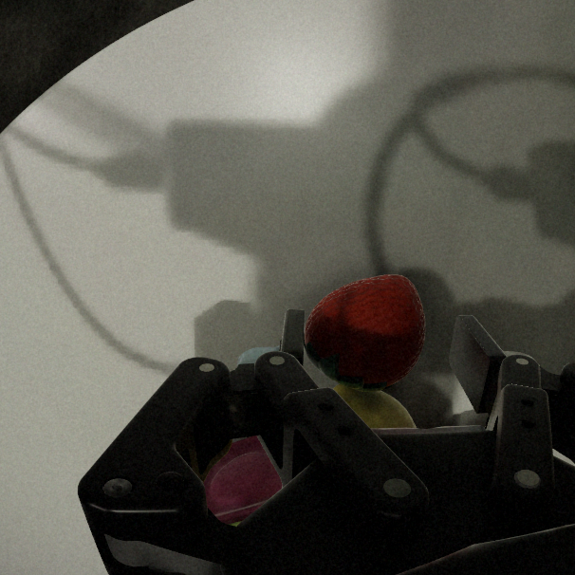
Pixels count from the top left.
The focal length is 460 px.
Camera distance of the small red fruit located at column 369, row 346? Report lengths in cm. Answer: 15.3 cm
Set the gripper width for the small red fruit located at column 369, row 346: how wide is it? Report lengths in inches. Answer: 1.8 in
